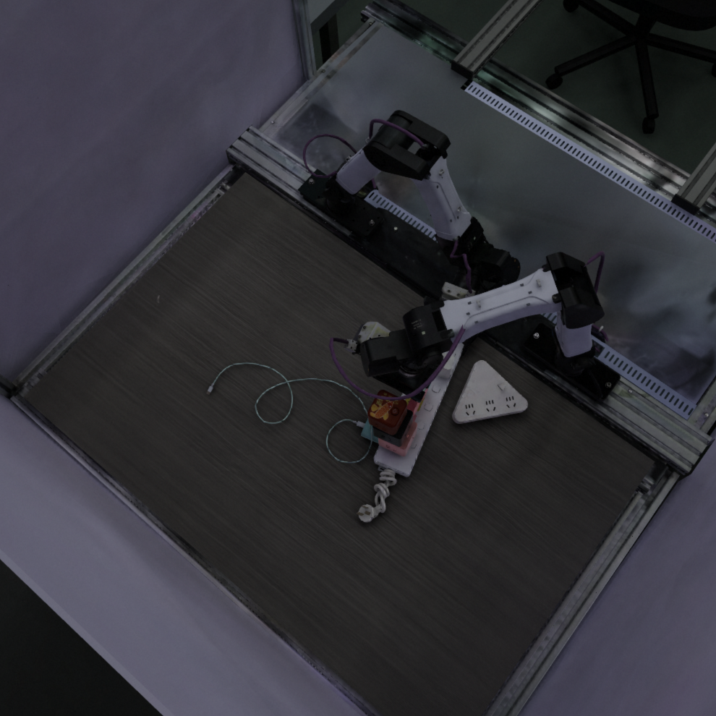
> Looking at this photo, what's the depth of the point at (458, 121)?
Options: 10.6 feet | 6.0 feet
6.0 feet
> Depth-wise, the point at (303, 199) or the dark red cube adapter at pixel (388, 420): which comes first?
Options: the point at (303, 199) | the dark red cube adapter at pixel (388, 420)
the dark red cube adapter at pixel (388, 420)
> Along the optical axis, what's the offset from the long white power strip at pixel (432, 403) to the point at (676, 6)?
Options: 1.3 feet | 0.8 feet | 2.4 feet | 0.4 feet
2.4 feet
